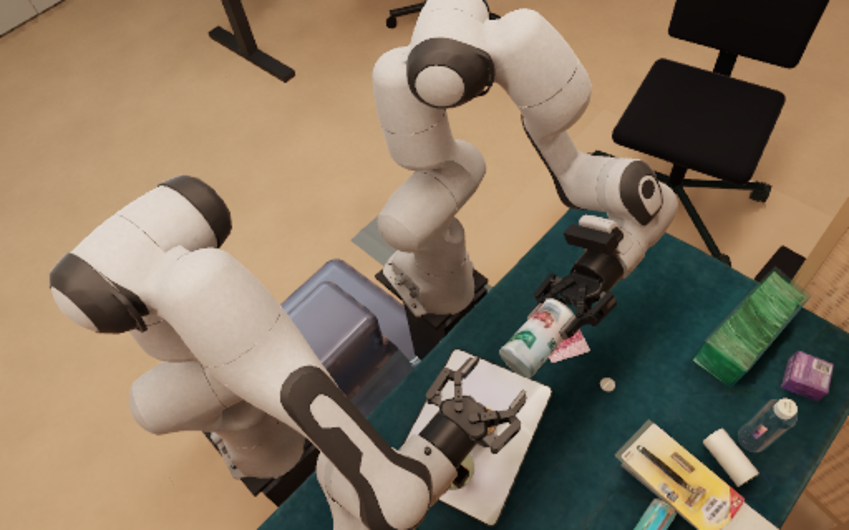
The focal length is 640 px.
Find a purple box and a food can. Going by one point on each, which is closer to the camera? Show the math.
Purple box: pixel (808, 373), depth: about 124.8 cm
Food can: pixel (539, 330), depth: about 102.4 cm
Compare the depths: 102.4 < 124.8
Closer: food can
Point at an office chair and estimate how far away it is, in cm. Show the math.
Location: (667, 121)
Opposite edges: (650, 70), (772, 130)
Size in the image = sqrt((772 - 650)^2 + (130 - 70)^2) = 136 px
Physical size: about 44.7 cm
Depth = focal length * physical size / size in the image = 640 * 44.7 / 136 = 210.4 cm
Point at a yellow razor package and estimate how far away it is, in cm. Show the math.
Location: (662, 459)
Opposite edges: (663, 500), (697, 459)
Size in the image = sqrt((697 - 663)^2 + (500 - 459)^2) = 53 px
Physical size: about 9.8 cm
Depth = focal length * physical size / size in the image = 640 * 9.8 / 53 = 118.3 cm
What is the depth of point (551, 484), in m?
1.214
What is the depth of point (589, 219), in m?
1.075
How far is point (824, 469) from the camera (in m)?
1.681
